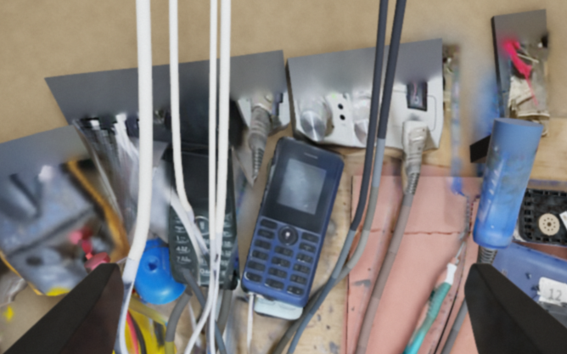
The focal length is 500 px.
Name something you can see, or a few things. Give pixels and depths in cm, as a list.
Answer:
- blue keypad phone [303, 211]: 37.2 cm
- blue tool handle [501, 196]: 34.2 cm
- green screwdriver [429, 314]: 37.9 cm

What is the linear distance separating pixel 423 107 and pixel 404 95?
18 mm

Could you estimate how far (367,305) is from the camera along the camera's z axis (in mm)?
388

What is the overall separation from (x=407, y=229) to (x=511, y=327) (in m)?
0.303

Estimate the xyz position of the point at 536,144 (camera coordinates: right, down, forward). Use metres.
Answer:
(0.166, -0.021, 0.332)

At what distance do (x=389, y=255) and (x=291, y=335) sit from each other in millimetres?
96

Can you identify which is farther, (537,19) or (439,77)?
(537,19)

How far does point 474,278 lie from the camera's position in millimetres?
120

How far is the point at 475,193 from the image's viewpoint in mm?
413

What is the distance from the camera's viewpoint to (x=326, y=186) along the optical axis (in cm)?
37.7

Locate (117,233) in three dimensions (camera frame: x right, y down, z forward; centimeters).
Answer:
(-11.8, 4.0, 35.3)

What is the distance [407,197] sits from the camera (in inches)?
15.20

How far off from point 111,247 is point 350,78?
22.1 centimetres

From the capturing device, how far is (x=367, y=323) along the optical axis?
1.240 feet

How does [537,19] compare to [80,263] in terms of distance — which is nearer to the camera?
[80,263]

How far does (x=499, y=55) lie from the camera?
0.436 meters

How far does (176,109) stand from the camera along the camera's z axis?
0.878 feet

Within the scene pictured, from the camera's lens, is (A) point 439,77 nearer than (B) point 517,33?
Yes
